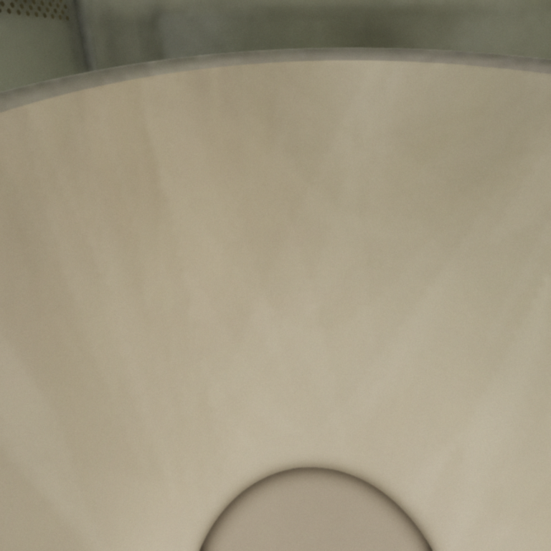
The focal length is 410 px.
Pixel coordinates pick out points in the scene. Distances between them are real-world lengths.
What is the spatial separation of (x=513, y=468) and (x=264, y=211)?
6.5cm

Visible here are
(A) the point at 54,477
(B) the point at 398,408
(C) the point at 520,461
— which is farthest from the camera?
(B) the point at 398,408

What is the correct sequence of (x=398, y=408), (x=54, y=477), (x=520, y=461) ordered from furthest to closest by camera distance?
(x=398, y=408) > (x=520, y=461) > (x=54, y=477)

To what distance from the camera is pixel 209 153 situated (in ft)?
0.212

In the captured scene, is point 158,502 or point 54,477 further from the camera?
point 158,502

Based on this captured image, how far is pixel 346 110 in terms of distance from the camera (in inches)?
2.61

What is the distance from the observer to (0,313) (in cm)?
4.5

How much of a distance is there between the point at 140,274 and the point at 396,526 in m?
0.092

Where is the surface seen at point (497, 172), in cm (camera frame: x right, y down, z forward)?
(3.4, -1.6, 6.3)

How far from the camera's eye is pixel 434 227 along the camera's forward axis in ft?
0.236

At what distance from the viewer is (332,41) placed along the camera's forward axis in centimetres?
22.8

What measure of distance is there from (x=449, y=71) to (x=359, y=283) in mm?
40

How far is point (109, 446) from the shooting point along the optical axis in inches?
2.54

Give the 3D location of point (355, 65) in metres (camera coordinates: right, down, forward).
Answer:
(0.012, -0.032, 0.063)

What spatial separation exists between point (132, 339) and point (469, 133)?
62 millimetres

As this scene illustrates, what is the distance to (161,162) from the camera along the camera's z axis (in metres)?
0.061

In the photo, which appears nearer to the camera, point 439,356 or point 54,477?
point 54,477

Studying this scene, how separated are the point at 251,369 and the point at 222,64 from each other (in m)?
0.061

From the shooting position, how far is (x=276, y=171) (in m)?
0.070

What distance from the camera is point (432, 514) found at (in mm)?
98

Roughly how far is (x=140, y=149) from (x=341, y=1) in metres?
0.210

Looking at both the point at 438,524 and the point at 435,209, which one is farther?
the point at 438,524

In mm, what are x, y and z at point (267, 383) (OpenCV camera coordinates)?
(-2, 25, 96)
